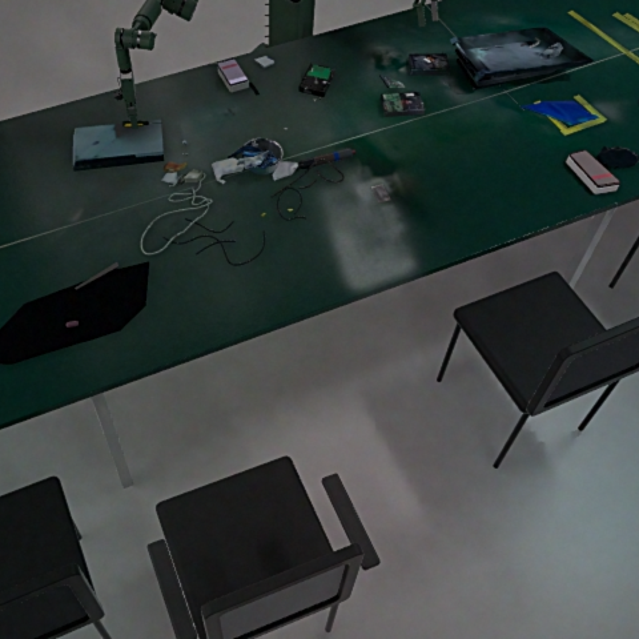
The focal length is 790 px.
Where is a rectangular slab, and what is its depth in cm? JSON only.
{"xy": [591, 171], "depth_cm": 267.3}
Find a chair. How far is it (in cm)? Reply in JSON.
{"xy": [534, 370], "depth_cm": 259.4}
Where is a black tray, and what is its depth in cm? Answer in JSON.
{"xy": [505, 63], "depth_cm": 295.7}
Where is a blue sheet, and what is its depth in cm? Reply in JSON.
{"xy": [561, 108], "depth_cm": 289.6}
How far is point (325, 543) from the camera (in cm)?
226.6
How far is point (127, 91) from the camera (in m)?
2.602
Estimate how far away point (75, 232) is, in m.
2.573
